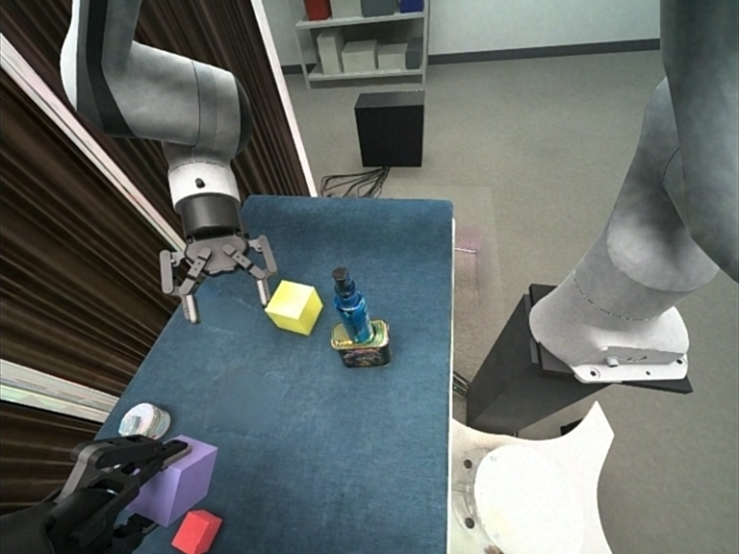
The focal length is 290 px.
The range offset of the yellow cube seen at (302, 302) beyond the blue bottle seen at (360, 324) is 129 mm.
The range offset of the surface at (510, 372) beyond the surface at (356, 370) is 90 mm.
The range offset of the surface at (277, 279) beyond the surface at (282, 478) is 227 mm.
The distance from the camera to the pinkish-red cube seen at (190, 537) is 375 mm.
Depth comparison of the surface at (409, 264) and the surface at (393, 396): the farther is the surface at (409, 264).
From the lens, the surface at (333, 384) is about 505 mm away.
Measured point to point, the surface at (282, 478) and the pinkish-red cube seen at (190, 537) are 124 mm apart.
